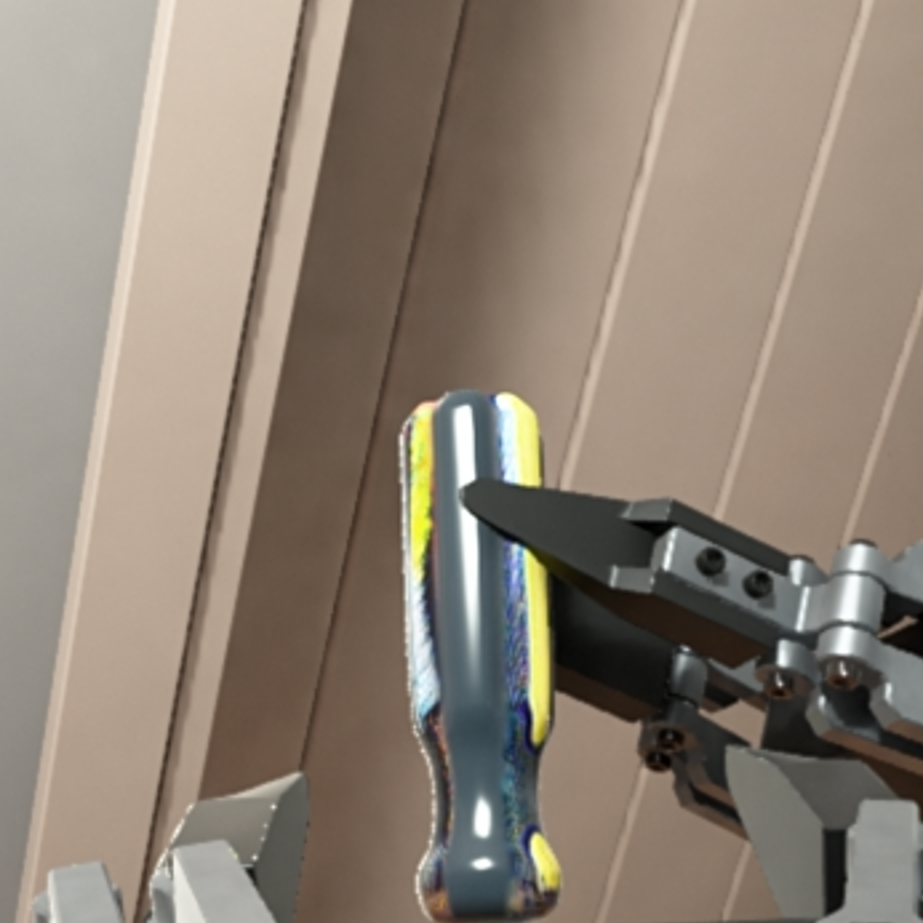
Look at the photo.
Should the gripper go up or down in the onboard camera view so it's aimed squarely at pixel <825, 670>?
Answer:
Up
Determine the left-right offset of pixel <825, 670> from the fingertips. (Unit: mm) Write numbers in words.
Answer:
Right by fifty-five millimetres
How far must the arm move sideways so the gripper is aligned with pixel <81, 526> in mm? Write numbers in words.
Answer:
Left by one hundred one millimetres
How far ahead, along the approach direction, is pixel <825, 670> from the gripper fingers in mm? Write numbers in words.
Answer:
Nineteen millimetres
Per the end effector's camera, does it need to go up or down to point at pixel <81, 526>?
Answer:
Up
How far ahead of the fingertips, along the gripper's axis, is pixel <81, 526> in mm? Write numbers in words.
Answer:
One hundred twenty-one millimetres
